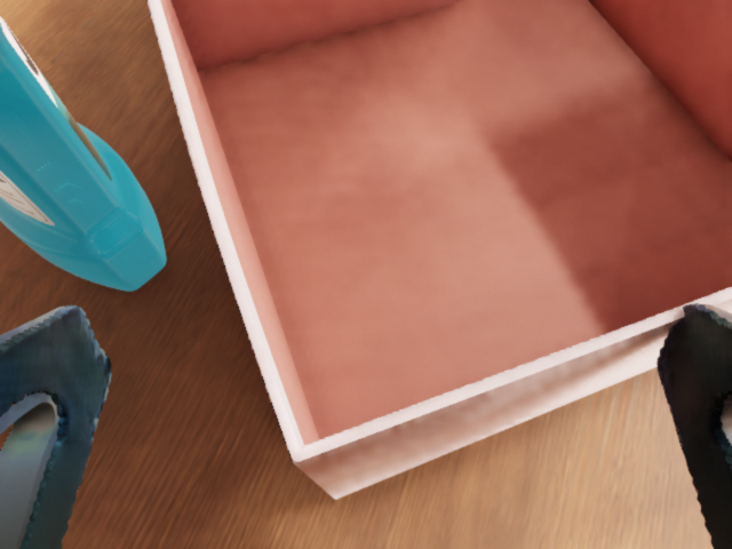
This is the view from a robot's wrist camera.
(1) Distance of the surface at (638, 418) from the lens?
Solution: 16.5 centimeters
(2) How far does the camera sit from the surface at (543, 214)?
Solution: 19.5 centimeters
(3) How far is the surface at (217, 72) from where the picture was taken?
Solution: 23.1 centimeters
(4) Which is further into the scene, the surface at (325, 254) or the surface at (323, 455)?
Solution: The surface at (325, 254)
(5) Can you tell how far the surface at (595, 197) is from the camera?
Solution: 19.9 centimeters
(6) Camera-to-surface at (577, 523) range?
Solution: 15.2 centimeters
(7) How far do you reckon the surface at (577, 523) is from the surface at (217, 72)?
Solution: 22.0 centimeters
